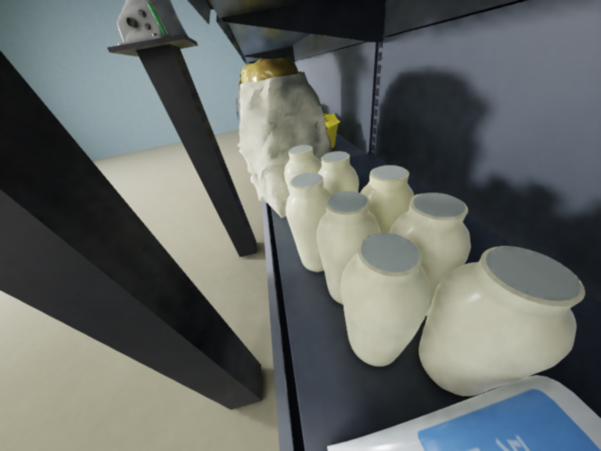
Q: Which of the two, the spot at pixel [522, 42] or the spot at pixel [488, 320], is further from the camera?
Options: the spot at pixel [522, 42] | the spot at pixel [488, 320]
A: the spot at pixel [522, 42]
Q: Of the spot at pixel [344, 131] and the cream-coloured bottle at [379, 304], which sits deeper in the scene?
Options: the cream-coloured bottle at [379, 304] | the spot at pixel [344, 131]
A: the spot at pixel [344, 131]
Q: Depth estimate for the spot at pixel [381, 64], please.
Options: 82 cm | 50 cm | 135 cm
A: 50 cm
